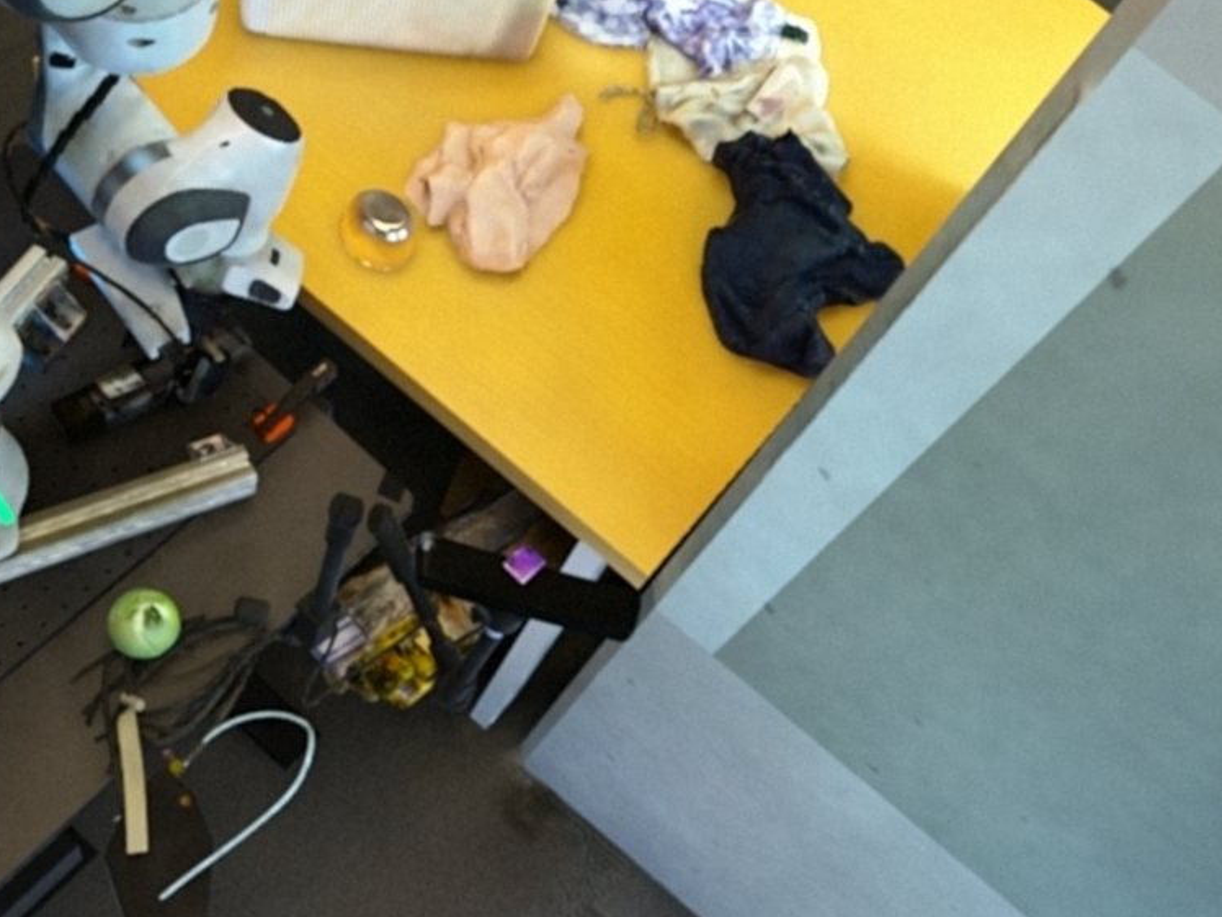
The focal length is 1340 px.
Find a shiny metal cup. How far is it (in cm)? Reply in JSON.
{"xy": [374, 224], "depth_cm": 146.7}
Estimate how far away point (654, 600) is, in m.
1.480
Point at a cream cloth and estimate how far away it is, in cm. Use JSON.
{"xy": [742, 107], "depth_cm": 172.6}
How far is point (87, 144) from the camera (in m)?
1.066
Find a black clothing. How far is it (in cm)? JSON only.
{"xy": [778, 213], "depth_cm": 160.3}
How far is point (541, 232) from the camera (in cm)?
157.3
